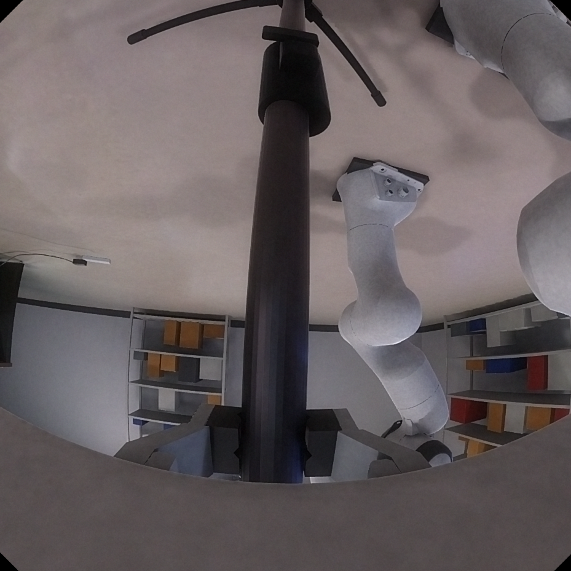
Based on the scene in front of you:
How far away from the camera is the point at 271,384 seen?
6.8 centimetres

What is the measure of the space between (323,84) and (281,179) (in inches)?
2.69

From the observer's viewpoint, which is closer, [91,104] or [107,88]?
[107,88]

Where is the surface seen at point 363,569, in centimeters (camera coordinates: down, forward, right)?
(3.2, 1.7, 0.9)

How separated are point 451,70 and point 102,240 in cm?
129.7

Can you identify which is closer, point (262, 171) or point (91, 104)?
point (262, 171)

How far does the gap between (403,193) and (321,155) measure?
202 mm

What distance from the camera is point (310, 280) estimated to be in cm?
153.4

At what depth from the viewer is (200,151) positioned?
528 mm

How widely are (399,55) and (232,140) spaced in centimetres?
36.5

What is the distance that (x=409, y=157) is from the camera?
50.9 centimetres

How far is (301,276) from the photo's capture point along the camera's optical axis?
0.079 metres

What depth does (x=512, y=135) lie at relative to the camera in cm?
35.9

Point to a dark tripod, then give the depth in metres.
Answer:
[272, 305], 0.074 metres

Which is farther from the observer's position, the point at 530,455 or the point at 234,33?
the point at 234,33

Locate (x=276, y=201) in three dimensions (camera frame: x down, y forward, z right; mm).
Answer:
(-26, 82, -3)

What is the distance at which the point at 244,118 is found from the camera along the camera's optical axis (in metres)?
0.439

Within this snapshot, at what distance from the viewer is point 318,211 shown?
786 millimetres
